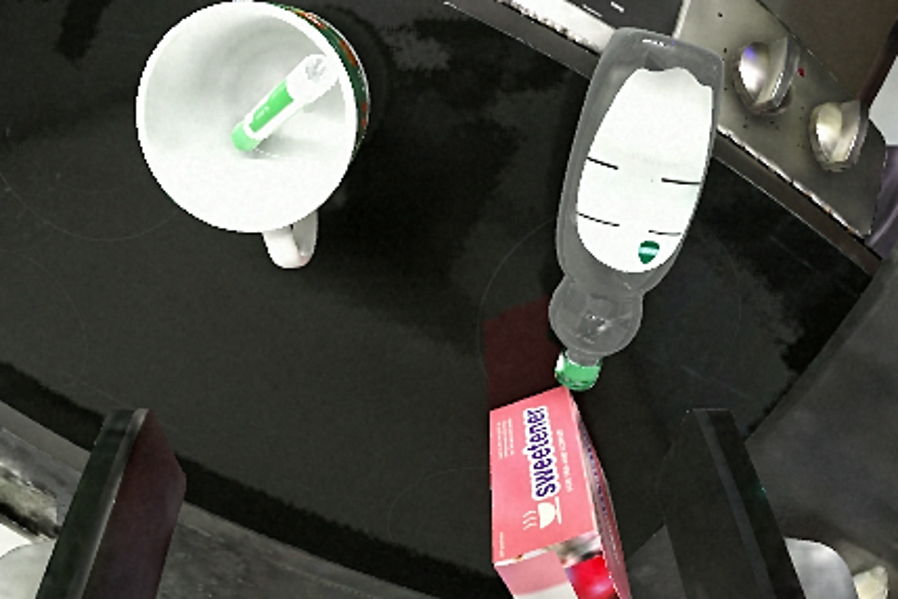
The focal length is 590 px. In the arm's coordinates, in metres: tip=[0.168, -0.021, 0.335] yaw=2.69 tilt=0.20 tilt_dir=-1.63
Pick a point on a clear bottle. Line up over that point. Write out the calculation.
Clear bottle: pixel (620, 124)
Spot straight below the gripper: (452, 116)
Offset right in the image ≈ 0.094 m
Offset up in the image ≈ 0.009 m
Image right, in the arm's axes = (cos(yaw), sin(yaw)) = (cos(2.69), sin(2.69)) = (-0.900, 0.436)
Image up, in the arm's axes = (-sin(yaw), cos(yaw)) = (-0.436, -0.900)
Move = offset right * image right + offset up * image up = 0.094 * (-0.900, 0.436) + 0.009 * (-0.436, -0.900) = (-0.089, 0.033) m
New position = tip + move = (0.168, -0.021) + (-0.089, 0.033) = (0.079, 0.012) m
Distance to move = sqrt((-0.089)^2 + 0.033^2) = 0.095 m
Already lined up (within 0.02 m)? 0.095 >= 0.02, so no
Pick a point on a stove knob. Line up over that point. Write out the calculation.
Stove knob: pixel (773, 93)
Spot straight below the gripper: (452, 116)
Offset right in the image ≈ 0.206 m
Offset up in the image ≈ 0.034 m
Image right, in the arm's axes = (cos(yaw), sin(yaw)) = (cos(2.69), sin(2.69)) = (-0.900, 0.436)
Image up, in the arm's axes = (-sin(yaw), cos(yaw)) = (-0.436, -0.900)
Move = offset right * image right + offset up * image up = 0.206 * (-0.900, 0.436) + 0.034 * (-0.436, -0.900) = (-0.200, 0.059) m
New position = tip + move = (0.168, -0.021) + (-0.200, 0.059) = (-0.032, 0.038) m
Distance to move = sqrt((-0.200)^2 + 0.059^2) = 0.209 m
Already lined up (within 0.02 m)? 0.209 >= 0.02, so no
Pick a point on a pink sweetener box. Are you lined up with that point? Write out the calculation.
Pink sweetener box: pixel (582, 545)
Spot straight below the gripper: (452, 116)
Offset right in the image ≈ 0.086 m
Offset up in the image ≈ -0.213 m
Image right, in the arm's axes = (cos(yaw), sin(yaw)) = (cos(2.69), sin(2.69)) = (-0.900, 0.436)
Image up, in the arm's axes = (-sin(yaw), cos(yaw)) = (-0.436, -0.900)
Move = offset right * image right + offset up * image up = 0.086 * (-0.900, 0.436) + (-0.213) * (-0.436, -0.900) = (0.015, 0.229) m
New position = tip + move = (0.168, -0.021) + (0.015, 0.229) = (0.183, 0.208) m
Distance to move = sqrt(0.015^2 + 0.229^2) = 0.229 m
Lined up (within 0.02 m)? 0.229 >= 0.02, so no
